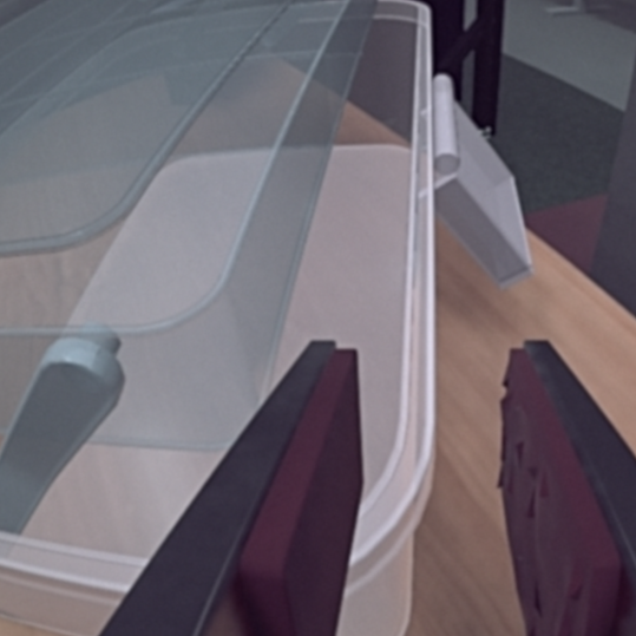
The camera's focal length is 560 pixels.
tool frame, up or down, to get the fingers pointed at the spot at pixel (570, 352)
down
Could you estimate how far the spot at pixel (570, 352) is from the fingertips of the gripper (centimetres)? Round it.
17
